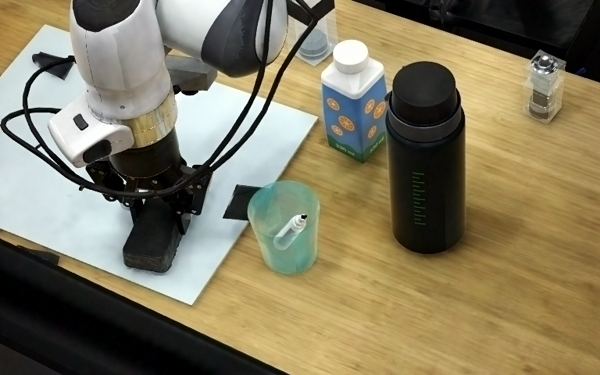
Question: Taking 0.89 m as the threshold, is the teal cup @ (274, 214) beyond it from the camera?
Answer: yes

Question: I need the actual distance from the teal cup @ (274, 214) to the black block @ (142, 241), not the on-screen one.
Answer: 0.15 m

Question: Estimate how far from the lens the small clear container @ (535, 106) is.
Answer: 1.77 m

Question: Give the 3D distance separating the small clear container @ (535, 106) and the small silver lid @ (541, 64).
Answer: 0.06 m

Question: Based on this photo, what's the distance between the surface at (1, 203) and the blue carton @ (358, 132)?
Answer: 0.42 m

